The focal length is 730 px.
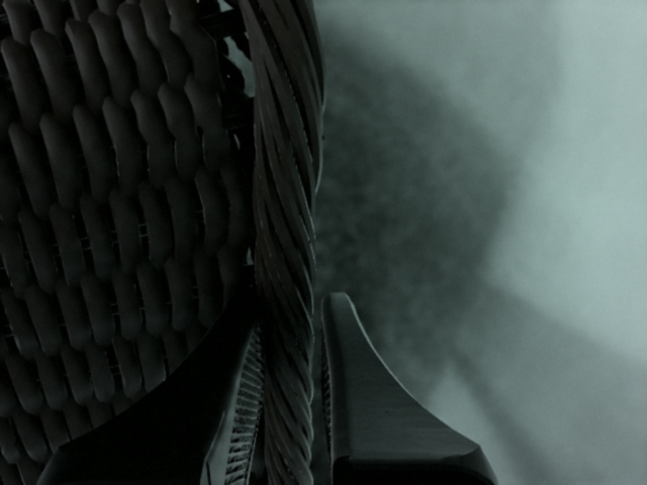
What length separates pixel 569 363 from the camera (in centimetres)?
16.0

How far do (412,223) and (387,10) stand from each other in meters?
0.061

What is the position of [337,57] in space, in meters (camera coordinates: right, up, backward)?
(0.004, 0.059, -0.232)

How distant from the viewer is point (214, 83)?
131mm

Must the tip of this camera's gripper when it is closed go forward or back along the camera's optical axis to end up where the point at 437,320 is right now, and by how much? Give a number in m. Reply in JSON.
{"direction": "forward", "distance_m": 0.033}

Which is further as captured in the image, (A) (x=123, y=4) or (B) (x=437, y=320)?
(B) (x=437, y=320)

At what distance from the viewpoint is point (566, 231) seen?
15.7 cm

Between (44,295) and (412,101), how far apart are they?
10.8cm

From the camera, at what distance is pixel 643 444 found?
14.6 centimetres

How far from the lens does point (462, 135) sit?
18.3 centimetres

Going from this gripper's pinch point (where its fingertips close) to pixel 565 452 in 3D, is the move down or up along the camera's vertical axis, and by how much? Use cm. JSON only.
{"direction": "down", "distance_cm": 2.7}

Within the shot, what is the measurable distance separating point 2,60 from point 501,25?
0.351ft

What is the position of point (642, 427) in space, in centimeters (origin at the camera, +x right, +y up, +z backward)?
(6.4, -3.7, -14.6)

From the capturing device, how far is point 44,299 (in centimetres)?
15.5

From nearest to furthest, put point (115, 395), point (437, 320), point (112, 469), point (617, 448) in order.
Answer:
point (112, 469) → point (617, 448) → point (115, 395) → point (437, 320)

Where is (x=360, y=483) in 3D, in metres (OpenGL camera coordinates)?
(0.005, -0.032, -0.096)

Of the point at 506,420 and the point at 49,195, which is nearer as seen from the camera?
the point at 49,195

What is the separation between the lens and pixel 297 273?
15.2 centimetres

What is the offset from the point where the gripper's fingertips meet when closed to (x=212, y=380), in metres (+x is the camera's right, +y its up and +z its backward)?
(-0.012, -0.003, 0.043)

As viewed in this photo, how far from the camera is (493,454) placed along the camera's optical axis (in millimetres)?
186

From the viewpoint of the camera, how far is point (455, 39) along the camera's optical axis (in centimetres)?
18.2

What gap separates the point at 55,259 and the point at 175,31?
5.7 centimetres

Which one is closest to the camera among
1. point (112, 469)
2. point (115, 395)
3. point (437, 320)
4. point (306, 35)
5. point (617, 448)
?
point (112, 469)

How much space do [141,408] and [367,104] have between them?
13.1cm

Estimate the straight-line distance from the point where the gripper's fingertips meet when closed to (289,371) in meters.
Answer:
0.010

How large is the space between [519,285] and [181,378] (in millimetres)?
85

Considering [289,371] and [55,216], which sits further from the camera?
[289,371]
